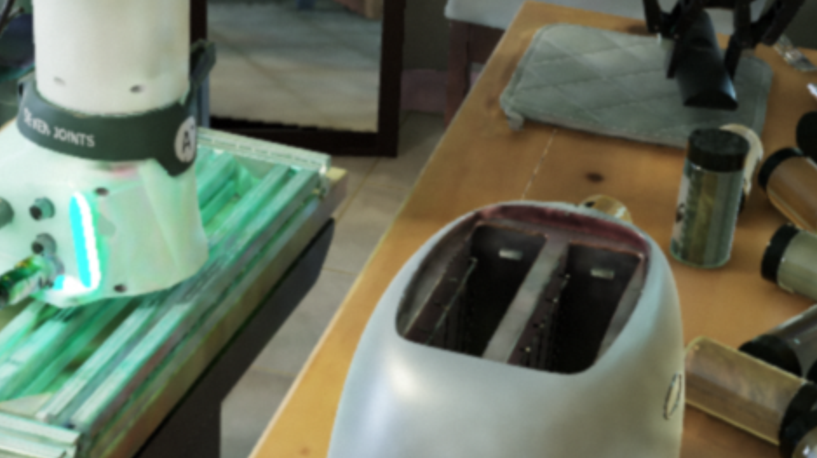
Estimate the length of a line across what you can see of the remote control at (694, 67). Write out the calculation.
Real span ≈ 4.2 cm
Edge pixels: (674, 74), (722, 59)
Span in pixels = √((722 − 674)² + (74 − 59)²) = 50 px
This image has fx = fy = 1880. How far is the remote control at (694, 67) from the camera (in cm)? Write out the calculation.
Depth = focal length × real span / span in pixels = 1880 × 4.2 / 50 = 157.9 cm
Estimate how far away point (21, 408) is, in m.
1.287
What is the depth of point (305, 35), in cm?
333.3
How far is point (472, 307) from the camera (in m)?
1.004
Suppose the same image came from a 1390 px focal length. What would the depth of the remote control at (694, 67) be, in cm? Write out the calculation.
Depth = focal length × real span / span in pixels = 1390 × 4.2 / 50 = 116.8 cm
